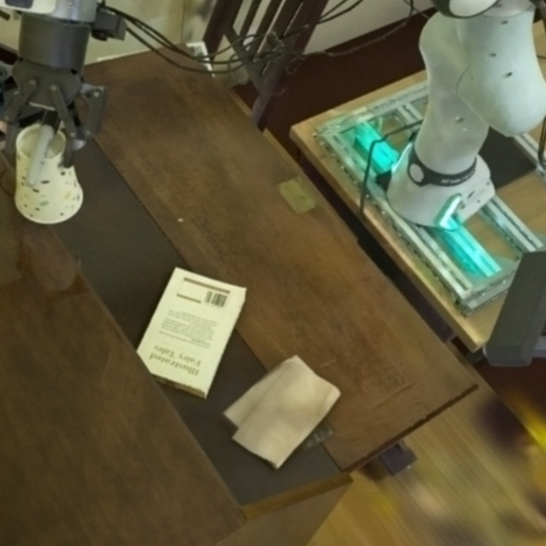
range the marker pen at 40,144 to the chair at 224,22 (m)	1.23
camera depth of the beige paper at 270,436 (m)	1.25
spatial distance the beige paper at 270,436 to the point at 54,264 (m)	0.43
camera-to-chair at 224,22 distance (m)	2.08
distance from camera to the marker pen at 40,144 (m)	0.97
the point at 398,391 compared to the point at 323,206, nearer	point at 398,391
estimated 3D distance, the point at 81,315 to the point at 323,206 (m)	0.68
